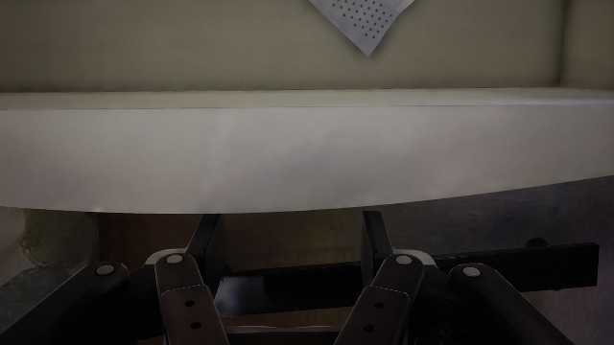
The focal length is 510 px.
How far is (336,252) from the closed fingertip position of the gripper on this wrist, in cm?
67.7

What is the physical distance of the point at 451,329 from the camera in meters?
0.144

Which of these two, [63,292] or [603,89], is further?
[603,89]

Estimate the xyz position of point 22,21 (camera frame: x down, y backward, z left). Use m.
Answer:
(-0.087, -0.295, 0.164)

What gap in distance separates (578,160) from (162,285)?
140 millimetres

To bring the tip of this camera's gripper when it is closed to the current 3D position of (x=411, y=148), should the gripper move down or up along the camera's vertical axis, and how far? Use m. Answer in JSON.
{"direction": "up", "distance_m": 0.031}

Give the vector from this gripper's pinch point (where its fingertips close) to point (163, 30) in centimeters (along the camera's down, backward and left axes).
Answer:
(-10.5, -9.9, 7.8)

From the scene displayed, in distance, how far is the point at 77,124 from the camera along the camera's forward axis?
167 millimetres

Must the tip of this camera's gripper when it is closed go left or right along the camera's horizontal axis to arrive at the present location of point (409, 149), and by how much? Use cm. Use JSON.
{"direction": "right", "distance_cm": 4.0}

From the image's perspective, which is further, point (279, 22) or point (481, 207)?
point (481, 207)

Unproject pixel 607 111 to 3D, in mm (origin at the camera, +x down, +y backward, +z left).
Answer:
(-20, -171, -100)

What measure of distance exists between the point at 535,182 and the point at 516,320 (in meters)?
0.068

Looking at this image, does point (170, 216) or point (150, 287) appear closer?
point (150, 287)

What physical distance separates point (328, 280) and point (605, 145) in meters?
0.575

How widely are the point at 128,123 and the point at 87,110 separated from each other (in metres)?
0.013

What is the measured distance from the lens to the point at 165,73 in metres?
0.303

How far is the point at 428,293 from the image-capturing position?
0.144 metres

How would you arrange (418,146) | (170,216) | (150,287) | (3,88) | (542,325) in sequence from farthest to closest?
(170,216), (3,88), (418,146), (150,287), (542,325)

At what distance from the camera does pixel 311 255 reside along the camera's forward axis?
0.863m

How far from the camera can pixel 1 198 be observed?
0.171m

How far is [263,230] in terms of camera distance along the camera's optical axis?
2.788 ft

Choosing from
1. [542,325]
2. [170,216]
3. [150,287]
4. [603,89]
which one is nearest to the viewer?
[542,325]

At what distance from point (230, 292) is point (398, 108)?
1.958 feet

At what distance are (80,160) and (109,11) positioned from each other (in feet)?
0.522

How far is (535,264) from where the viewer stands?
2.395ft

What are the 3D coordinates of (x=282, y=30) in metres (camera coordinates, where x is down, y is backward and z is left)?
(-0.083, -0.300, 0.014)

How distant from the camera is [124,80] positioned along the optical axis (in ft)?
0.995
